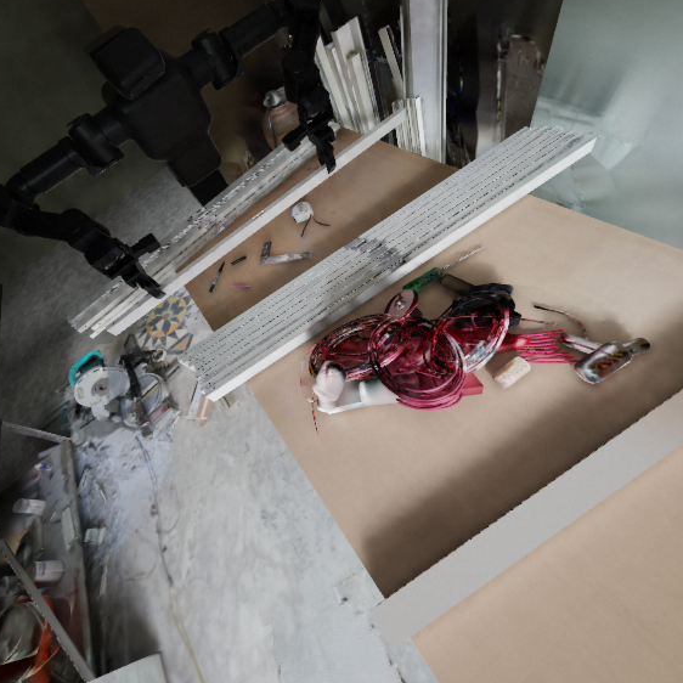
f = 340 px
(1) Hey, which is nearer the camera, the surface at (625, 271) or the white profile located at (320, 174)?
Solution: The surface at (625, 271), I think.
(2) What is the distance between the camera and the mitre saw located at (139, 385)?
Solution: Roughly 213.6 cm.
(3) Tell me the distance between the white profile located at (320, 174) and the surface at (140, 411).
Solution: Looks like 183.7 cm.
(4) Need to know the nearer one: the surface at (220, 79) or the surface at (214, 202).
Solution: The surface at (220, 79), I think.
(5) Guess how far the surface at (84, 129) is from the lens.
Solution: The surface at (84, 129) sits about 78.6 cm away.
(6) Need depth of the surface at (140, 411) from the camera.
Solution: 205.9 cm or so.
